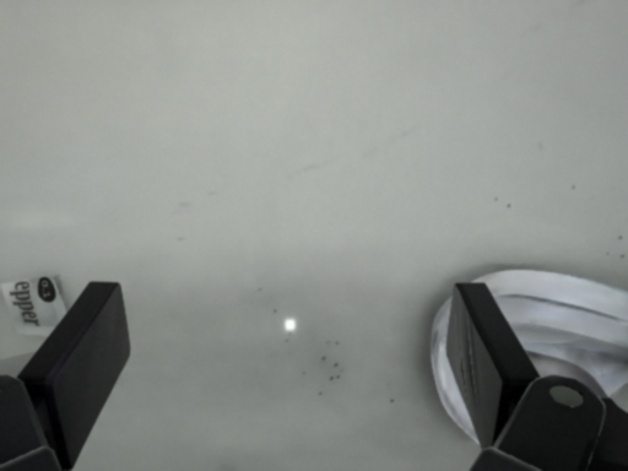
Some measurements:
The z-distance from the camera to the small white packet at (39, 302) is 0.21 m.
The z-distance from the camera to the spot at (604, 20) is 0.18 m.
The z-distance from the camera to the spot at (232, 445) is 0.25 m.
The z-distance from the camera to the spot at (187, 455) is 0.25 m.
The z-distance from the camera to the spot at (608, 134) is 0.19 m.
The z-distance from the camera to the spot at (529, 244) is 0.21 m.
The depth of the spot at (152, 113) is 0.19 m.
